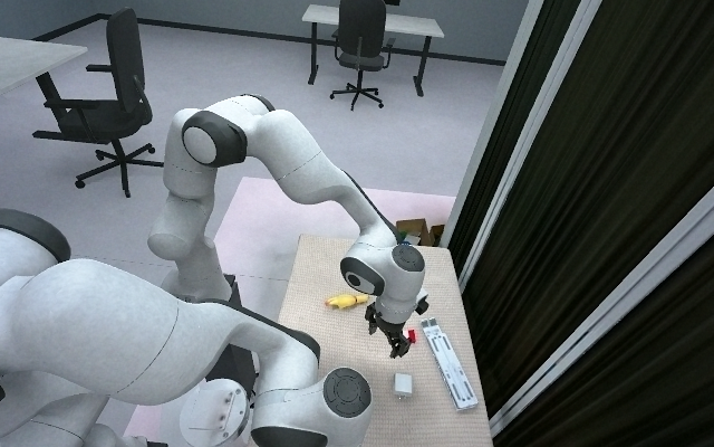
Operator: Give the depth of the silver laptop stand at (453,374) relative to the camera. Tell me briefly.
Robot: Depth: 99.0 cm.
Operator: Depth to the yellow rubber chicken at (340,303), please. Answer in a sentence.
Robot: The depth is 112.3 cm.
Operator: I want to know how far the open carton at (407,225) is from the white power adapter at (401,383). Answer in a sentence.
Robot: It's about 132.0 cm.
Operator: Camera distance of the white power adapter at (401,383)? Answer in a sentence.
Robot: Its depth is about 94.9 cm.
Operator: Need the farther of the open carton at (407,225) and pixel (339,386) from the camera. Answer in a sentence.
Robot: The open carton at (407,225) sits farther back.
